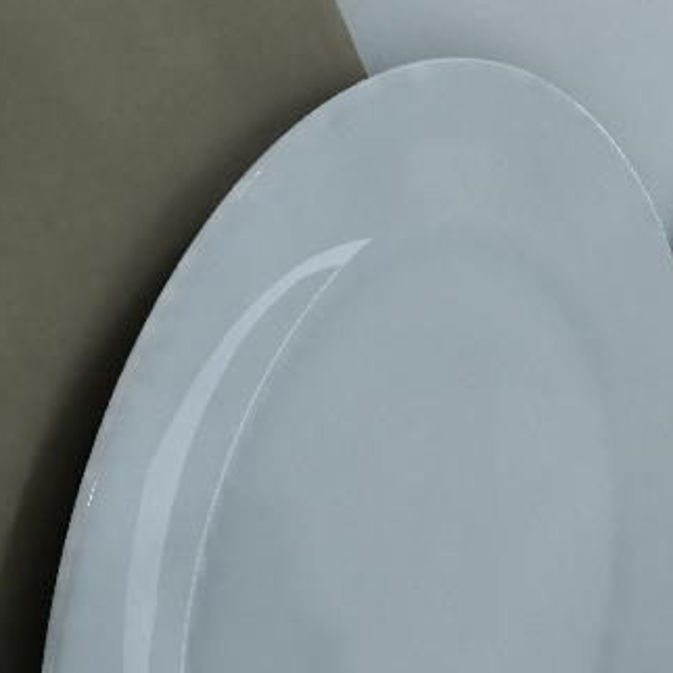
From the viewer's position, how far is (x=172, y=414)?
125 millimetres

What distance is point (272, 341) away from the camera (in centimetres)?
14.2

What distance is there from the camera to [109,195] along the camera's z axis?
13.1 cm

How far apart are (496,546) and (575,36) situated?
10.9 centimetres

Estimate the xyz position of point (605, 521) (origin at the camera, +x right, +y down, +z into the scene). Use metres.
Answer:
(0.060, 0.041, 0.232)

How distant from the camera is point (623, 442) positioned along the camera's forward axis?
234mm

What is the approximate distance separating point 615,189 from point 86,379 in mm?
125

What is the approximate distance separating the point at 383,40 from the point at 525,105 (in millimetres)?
28

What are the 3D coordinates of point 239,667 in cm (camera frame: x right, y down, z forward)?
(-1.4, 4.7, 14.6)

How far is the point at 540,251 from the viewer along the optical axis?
201 mm

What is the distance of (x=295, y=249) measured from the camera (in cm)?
14.2

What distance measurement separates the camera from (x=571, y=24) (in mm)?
222

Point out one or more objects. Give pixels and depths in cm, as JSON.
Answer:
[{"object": "large white plate", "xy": [454, 444], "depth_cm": 18.6}]

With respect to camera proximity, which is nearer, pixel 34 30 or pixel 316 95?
pixel 34 30

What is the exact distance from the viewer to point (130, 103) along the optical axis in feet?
0.44

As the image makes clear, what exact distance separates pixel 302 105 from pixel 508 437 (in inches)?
3.12
